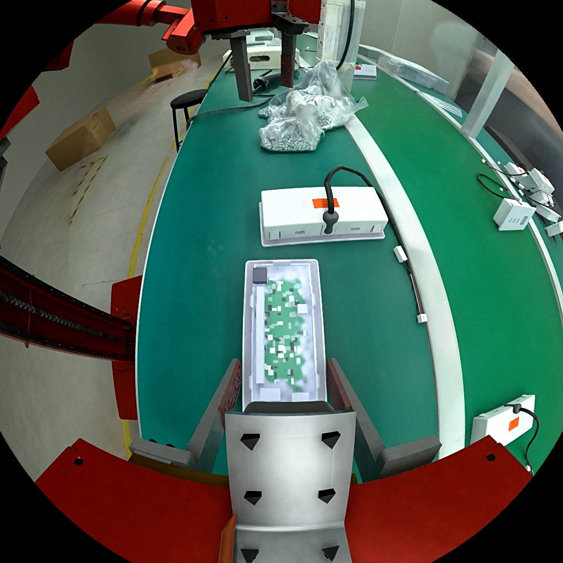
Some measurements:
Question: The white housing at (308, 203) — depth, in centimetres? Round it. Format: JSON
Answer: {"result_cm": 21}

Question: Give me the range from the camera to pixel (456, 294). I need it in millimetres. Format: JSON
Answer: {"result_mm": 207}

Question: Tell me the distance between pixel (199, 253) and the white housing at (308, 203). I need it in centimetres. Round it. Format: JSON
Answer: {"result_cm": 13}

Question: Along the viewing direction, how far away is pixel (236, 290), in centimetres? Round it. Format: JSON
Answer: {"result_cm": 21}

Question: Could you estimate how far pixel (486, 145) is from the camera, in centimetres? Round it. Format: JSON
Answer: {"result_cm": 39}

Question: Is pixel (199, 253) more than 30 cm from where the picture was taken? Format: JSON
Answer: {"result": false}

